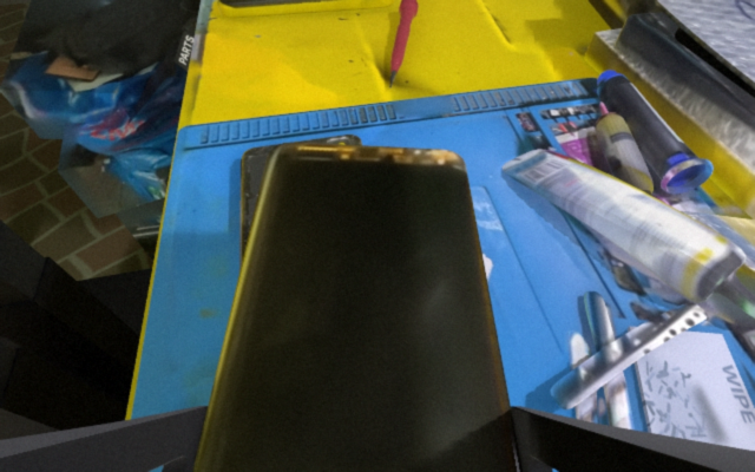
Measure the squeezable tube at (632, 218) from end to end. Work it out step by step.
True size ≈ 12.2 cm
Edge pixels: (531, 151), (729, 283)
Size in pixels = sqrt((729 - 531)^2 + (283 - 151)^2) = 238 px
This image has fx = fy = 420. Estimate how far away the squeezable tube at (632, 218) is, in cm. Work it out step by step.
Distance from the camera = focal length * true size / size in pixels = 420 * 12.2 / 238 = 21.5 cm
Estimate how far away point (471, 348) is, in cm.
12.2
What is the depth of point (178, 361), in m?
0.19
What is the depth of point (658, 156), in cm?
24.5
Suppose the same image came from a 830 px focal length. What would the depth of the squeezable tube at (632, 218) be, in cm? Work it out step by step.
Distance from the camera = focal length * true size / size in pixels = 830 * 12.2 / 238 = 42.5 cm
